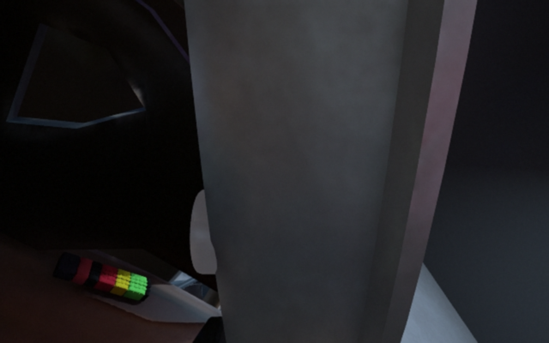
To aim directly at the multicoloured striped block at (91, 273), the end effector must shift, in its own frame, down.
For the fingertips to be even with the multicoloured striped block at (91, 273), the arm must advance 14.5 cm.
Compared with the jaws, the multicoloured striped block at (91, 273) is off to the left.
